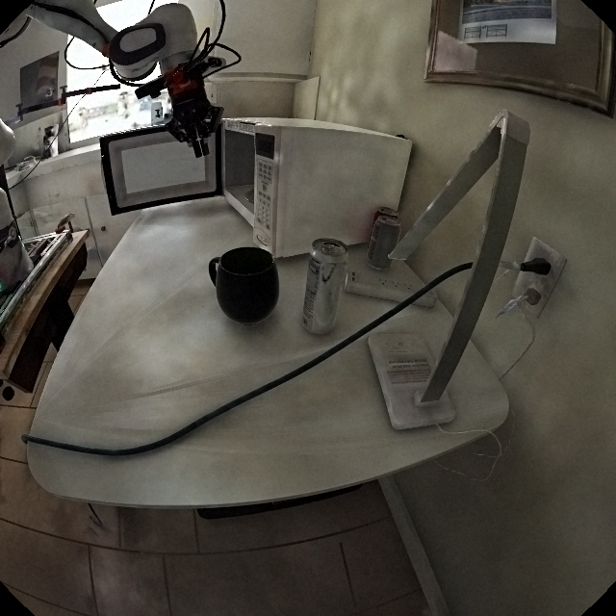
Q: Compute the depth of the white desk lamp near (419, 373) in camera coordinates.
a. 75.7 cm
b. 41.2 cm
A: b
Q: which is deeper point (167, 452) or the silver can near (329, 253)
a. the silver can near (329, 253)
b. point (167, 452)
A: a
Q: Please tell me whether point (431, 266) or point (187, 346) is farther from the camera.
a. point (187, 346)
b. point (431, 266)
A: b
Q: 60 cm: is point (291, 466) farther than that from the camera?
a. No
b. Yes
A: a
